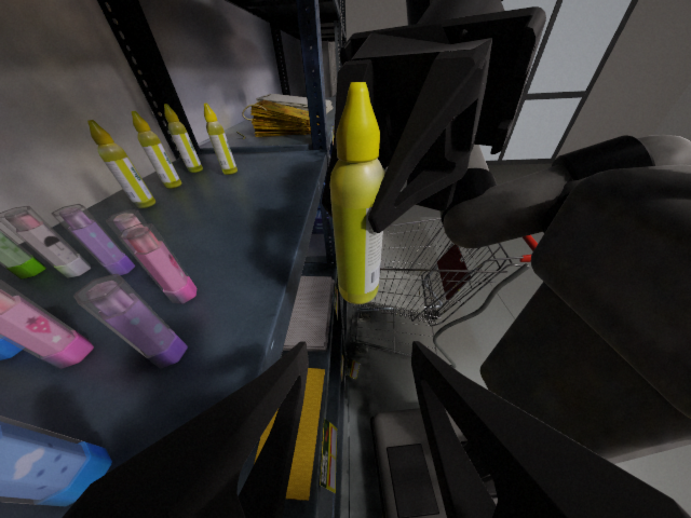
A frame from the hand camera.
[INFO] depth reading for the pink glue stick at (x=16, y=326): 14cm
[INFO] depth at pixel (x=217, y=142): 43cm
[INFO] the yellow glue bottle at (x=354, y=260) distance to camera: 13cm
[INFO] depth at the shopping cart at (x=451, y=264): 111cm
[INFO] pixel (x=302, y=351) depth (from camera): 10cm
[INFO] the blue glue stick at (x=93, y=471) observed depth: 12cm
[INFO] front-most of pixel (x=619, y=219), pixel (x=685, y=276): Pixel (x=685, y=276)
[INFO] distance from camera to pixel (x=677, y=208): 16cm
